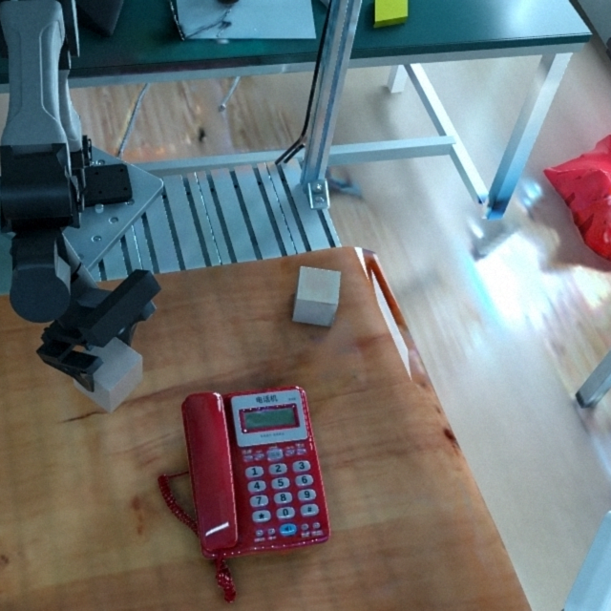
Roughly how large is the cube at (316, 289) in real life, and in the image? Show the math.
Actual size ≈ 8.0 cm
Endpoints: (312, 323), (320, 269)
Apparent size = sqrt((320 - 312)^2 + (323 - 269)^2) = 55 px
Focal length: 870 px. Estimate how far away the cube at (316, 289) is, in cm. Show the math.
Depth = focal length * actual size / apparent size = 870 * 8.0 / 55 = 126.5 cm
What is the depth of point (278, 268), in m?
1.34
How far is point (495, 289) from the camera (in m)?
2.28
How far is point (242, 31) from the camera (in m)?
1.66
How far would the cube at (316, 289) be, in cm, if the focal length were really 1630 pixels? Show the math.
Depth = focal length * actual size / apparent size = 1630 * 8.0 / 55 = 237.1 cm
